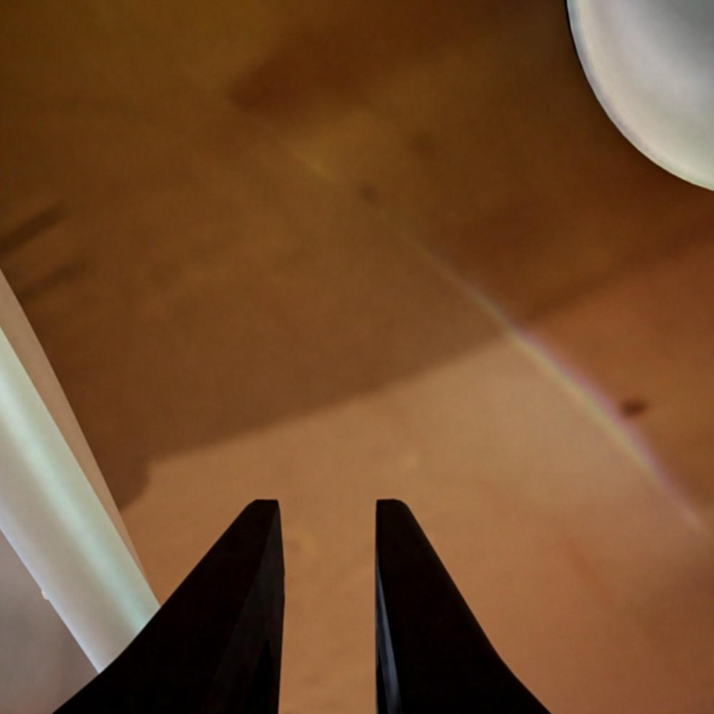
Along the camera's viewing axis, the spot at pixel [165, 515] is 0.283 meters out.
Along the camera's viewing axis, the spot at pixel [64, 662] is 0.223 meters out.
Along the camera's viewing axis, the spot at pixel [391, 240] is 0.224 meters out.
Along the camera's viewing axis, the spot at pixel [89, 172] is 0.206 meters out.
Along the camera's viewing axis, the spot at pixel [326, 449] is 0.270 meters out.
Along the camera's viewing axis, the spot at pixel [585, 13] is 0.153 meters out.
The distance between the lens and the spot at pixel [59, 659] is 0.223 meters.
